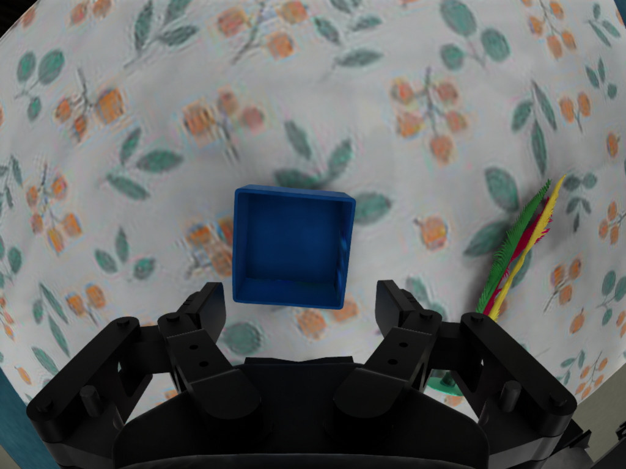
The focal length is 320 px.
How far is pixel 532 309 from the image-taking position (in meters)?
0.240

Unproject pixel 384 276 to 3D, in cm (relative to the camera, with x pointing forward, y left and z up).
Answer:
(22.6, -5.2, -3.1)

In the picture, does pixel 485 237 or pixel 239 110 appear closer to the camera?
pixel 239 110

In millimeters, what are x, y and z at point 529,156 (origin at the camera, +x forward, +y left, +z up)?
(210, -175, 63)

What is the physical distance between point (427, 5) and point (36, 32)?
339mm

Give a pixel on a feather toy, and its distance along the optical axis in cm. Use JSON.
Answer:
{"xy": [498, 271], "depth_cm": 20.7}

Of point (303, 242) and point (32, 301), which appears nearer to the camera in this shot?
point (303, 242)

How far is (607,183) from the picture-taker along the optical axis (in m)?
0.217

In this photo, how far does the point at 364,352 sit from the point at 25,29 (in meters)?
0.432

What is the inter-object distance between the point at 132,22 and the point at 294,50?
0.430 ft

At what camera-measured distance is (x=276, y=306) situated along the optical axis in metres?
0.227

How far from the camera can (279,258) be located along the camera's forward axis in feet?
0.652

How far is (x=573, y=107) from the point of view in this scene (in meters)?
0.201

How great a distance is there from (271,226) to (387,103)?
11.4cm

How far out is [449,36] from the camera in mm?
188

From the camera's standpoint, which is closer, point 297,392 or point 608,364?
point 297,392

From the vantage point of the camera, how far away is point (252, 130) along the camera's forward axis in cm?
20.0

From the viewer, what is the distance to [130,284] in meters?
0.220

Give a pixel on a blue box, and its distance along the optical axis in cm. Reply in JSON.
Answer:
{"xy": [283, 267], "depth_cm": 20.0}
